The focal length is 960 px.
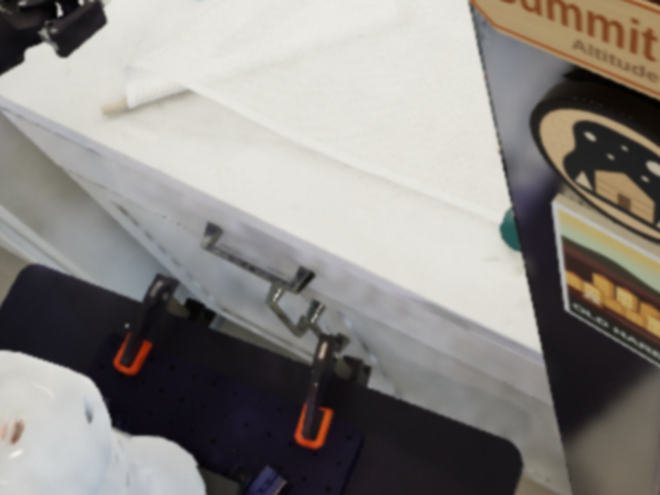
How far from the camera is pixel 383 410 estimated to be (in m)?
0.925

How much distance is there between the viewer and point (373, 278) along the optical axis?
0.888 meters

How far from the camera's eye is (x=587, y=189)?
272 mm

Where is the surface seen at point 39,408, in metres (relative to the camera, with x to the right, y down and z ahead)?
(-0.164, 0.091, 0.537)

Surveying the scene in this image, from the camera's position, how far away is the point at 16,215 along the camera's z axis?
1.361m

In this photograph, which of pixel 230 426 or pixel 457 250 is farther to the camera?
pixel 230 426

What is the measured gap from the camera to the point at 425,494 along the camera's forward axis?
0.884m

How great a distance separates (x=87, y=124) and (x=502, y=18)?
34.34 inches

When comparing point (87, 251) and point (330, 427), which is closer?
point (330, 427)

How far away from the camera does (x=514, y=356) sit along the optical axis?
92.4cm

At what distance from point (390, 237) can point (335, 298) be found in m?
0.262

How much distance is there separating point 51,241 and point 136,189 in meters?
0.331

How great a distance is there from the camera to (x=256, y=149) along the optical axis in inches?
37.90

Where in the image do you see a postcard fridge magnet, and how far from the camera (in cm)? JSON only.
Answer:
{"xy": [622, 274], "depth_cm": 31.4}

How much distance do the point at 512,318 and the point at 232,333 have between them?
1.170 metres

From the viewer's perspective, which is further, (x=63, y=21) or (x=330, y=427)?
(x=330, y=427)

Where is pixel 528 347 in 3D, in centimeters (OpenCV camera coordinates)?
(16.7, 8.4, 81.2)

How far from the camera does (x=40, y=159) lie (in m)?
1.358
